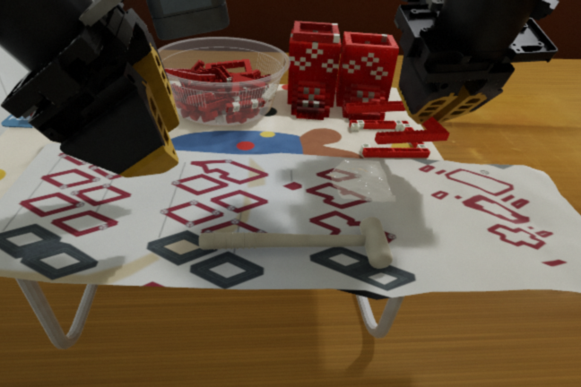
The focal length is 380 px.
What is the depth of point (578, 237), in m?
0.328
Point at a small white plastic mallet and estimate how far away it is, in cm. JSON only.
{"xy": [373, 225], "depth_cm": 29.7}
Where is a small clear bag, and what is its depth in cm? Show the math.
Pixel: (358, 184)
Edge pixels: (331, 179), (387, 181)
Apparent size = √((387 − 331)² + (181 − 179)²) = 56 px
True size ≈ 5.7 cm
Depth = focal length × true size / apparent size = 380 × 5.7 / 56 = 38.7 cm
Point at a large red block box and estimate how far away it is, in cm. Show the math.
Pixel: (321, 75)
Edge pixels: (305, 119), (315, 41)
Apparent size = √((315 − 305)² + (119 − 41)²) = 79 px
True size ≈ 9.3 cm
Depth = focal length × true size / apparent size = 380 × 9.3 / 79 = 44.7 cm
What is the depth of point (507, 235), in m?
0.320
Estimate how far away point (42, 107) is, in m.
0.227
